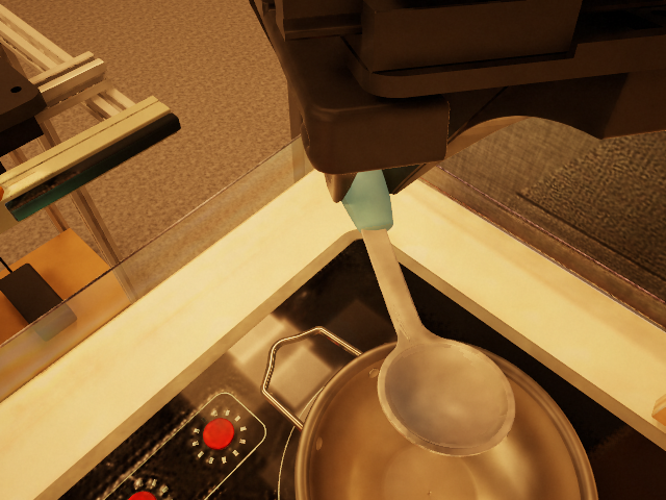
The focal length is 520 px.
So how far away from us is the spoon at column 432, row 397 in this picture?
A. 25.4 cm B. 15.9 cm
B. 15.9 cm
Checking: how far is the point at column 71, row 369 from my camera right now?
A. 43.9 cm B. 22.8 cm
B. 22.8 cm
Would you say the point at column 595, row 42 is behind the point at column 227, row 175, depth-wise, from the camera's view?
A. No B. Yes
A. No
